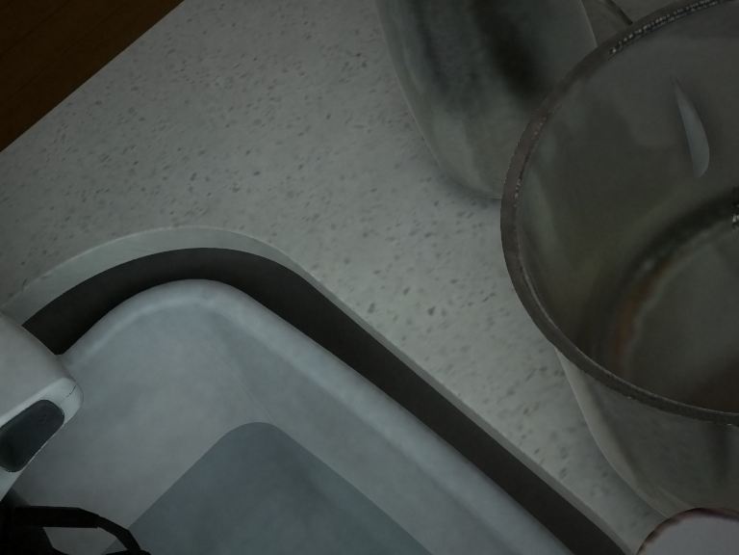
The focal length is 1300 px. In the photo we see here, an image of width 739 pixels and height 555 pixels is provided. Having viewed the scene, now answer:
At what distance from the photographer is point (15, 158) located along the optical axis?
69.6 cm

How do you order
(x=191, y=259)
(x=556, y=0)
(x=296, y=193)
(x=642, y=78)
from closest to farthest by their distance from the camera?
1. (x=642, y=78)
2. (x=556, y=0)
3. (x=296, y=193)
4. (x=191, y=259)

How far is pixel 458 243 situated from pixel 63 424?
0.18 meters

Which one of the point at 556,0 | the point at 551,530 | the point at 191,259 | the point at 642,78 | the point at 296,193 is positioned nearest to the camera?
the point at 642,78

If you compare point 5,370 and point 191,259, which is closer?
point 5,370

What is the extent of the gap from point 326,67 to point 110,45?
171.9 cm

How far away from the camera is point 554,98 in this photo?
0.43 metres

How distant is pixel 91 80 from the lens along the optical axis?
713mm

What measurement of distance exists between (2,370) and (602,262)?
23.6 centimetres

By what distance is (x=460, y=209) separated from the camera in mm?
567

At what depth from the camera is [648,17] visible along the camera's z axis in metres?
0.44

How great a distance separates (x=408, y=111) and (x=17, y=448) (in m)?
0.24

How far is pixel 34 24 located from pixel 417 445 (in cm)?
203.8

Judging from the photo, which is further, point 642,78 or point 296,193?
point 296,193

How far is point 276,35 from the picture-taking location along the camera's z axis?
68.0 centimetres

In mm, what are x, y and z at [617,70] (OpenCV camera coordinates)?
(85, -71, 444)

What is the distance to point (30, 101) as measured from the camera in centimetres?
227.2

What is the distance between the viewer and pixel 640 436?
1.275ft

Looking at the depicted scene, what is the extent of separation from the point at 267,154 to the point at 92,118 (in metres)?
0.12

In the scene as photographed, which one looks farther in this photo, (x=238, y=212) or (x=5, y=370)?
(x=238, y=212)

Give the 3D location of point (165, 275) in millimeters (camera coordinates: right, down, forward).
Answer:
(-103, -1, 659)

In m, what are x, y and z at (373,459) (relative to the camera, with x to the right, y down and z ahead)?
(0.002, 0.084, 0.598)

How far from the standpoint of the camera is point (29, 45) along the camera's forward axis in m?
2.37
